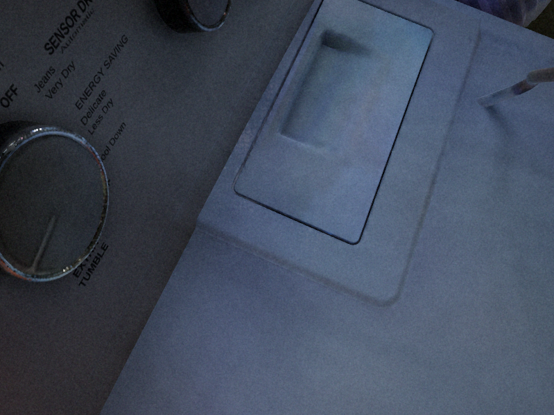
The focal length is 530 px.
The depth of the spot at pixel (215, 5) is 11.8 inches.
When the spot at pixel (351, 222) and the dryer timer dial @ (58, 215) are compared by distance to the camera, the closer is the dryer timer dial @ (58, 215).
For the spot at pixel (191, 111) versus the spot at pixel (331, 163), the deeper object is the spot at pixel (331, 163).
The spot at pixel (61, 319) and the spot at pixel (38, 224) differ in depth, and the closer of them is the spot at pixel (38, 224).
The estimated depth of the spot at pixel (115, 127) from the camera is 10.8 inches.
